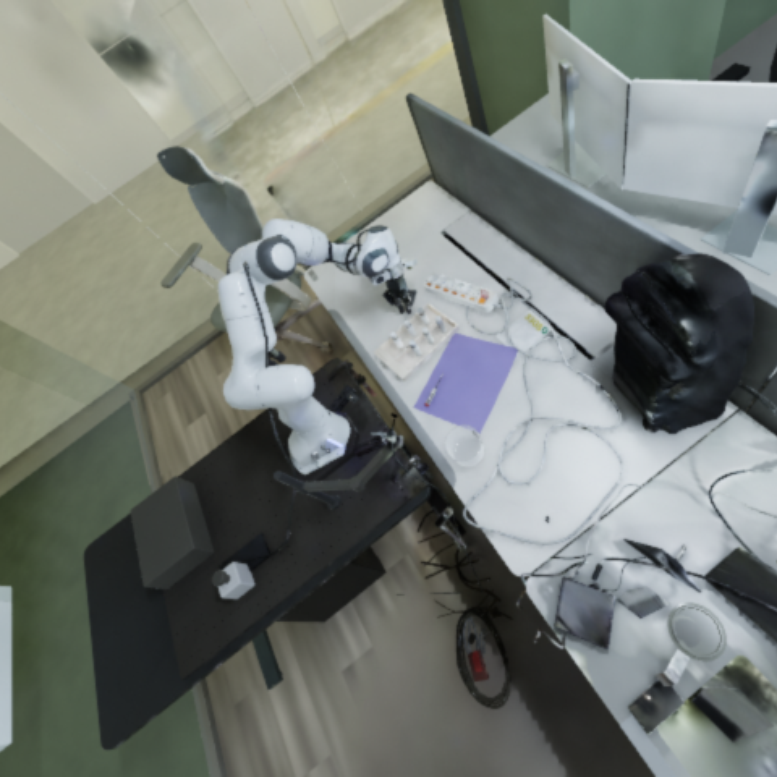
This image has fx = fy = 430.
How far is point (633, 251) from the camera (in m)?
1.122
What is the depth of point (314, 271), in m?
1.983
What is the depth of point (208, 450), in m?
2.643
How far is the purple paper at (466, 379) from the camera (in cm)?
153.9
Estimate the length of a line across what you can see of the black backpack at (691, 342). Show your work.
Physical span ≈ 32.8 cm
Opposite edges: (613, 350), (752, 336)
Span in the image = sqrt((752 - 613)^2 + (350 - 336)^2) = 140 px
